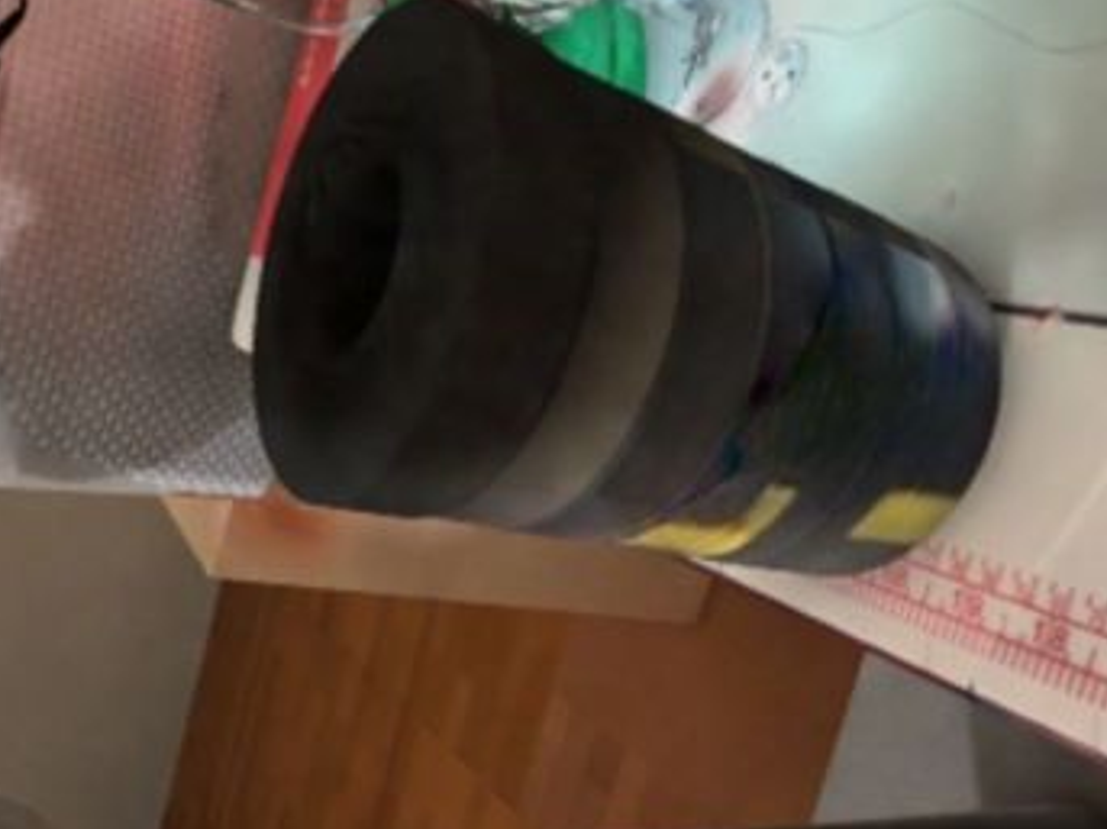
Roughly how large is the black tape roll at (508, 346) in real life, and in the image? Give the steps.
Physical span: about 19.7 cm
Edges: (277, 200), (935, 528)
Span in pixels = sqrt((935 - 277)^2 + (528 - 200)^2) = 735 px
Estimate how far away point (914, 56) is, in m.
0.33
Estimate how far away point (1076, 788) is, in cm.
76.1
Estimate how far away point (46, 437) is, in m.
0.81
